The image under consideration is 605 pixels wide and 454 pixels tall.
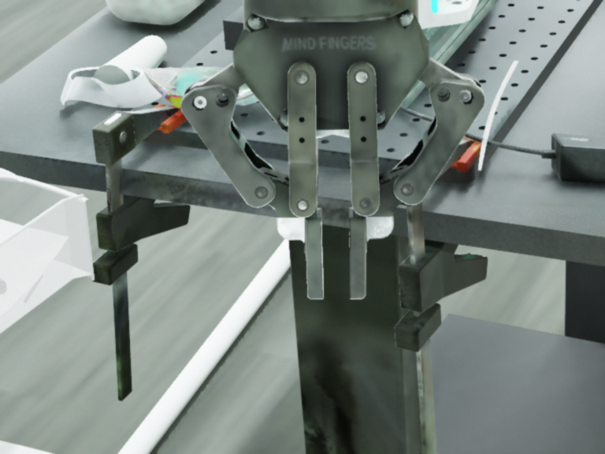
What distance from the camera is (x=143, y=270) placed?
103.44 inches

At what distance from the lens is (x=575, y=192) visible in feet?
3.69

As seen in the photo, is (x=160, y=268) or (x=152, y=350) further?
(x=160, y=268)

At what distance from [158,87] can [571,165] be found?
1.027ft

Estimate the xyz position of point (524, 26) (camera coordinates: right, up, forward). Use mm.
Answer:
(180, 163, 1350)

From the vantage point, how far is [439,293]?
1.15 metres

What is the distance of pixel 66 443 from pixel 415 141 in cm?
118.7

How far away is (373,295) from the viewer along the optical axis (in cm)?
125.0

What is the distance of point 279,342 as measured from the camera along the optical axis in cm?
242.3

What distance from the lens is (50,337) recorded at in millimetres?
2475

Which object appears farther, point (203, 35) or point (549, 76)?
point (203, 35)

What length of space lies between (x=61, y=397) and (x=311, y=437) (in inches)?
41.32

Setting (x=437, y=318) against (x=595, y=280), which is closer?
(x=437, y=318)

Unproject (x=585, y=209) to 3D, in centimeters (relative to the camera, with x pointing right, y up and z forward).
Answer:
(18.8, 1.2, 110.3)

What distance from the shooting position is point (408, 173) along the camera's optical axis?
0.72 m

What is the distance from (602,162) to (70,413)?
1326 millimetres

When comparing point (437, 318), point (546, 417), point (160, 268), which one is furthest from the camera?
point (160, 268)

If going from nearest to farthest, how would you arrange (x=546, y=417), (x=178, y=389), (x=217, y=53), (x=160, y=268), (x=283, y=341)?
(x=217, y=53)
(x=546, y=417)
(x=178, y=389)
(x=283, y=341)
(x=160, y=268)

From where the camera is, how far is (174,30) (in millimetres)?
1431

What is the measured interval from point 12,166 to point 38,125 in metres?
0.05

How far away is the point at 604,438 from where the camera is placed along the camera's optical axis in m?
1.86

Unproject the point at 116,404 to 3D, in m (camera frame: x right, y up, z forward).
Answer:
(-0.258, -0.247, 2.313)

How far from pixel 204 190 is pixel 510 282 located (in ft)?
4.59
